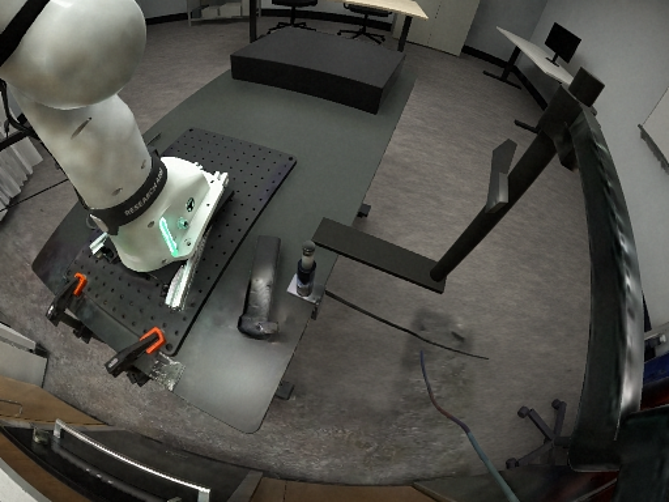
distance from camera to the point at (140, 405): 92.7 cm
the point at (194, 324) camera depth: 40.5 cm
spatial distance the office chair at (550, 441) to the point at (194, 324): 154.8 cm
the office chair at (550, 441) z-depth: 90.4 cm
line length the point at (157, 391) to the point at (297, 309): 100.5 cm
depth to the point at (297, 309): 44.2 cm
